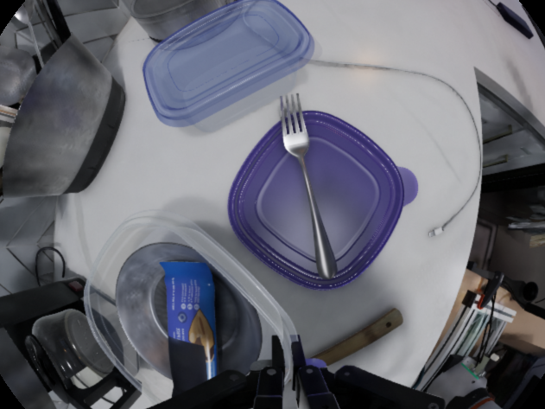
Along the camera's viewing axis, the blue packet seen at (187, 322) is 148 millimeters out.
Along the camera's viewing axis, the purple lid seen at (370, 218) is 214 millimeters out.
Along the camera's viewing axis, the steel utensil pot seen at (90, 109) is 179 millimeters out.
